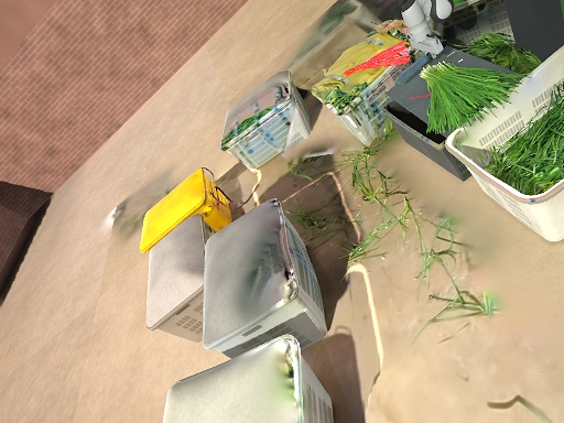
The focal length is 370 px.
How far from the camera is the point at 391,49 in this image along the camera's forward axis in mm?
2023

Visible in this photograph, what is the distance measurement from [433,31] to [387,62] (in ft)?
1.24

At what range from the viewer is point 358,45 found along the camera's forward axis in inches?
88.94

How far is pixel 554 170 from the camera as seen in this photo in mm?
1284

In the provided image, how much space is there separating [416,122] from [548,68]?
0.71m

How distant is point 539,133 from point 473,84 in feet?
1.04

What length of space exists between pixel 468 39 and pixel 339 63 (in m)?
0.73

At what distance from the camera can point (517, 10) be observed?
168.5cm

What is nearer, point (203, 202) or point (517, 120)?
point (517, 120)

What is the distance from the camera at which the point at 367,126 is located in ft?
7.07

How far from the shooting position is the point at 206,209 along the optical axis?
8.198ft

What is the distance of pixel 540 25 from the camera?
167.2 cm

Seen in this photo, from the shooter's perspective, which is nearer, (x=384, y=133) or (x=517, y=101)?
(x=517, y=101)

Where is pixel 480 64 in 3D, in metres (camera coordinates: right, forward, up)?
(0.892, 1.639, 0.660)

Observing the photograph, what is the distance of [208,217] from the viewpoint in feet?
8.38

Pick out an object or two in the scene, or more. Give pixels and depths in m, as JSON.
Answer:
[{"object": "yellow cover", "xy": [169, 217], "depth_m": 2.530}, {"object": "yellow sack", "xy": [351, 58], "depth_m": 2.180}]

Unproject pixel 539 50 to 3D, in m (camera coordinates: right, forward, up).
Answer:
(1.240, 1.761, 0.778)

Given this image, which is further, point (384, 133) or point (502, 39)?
point (384, 133)
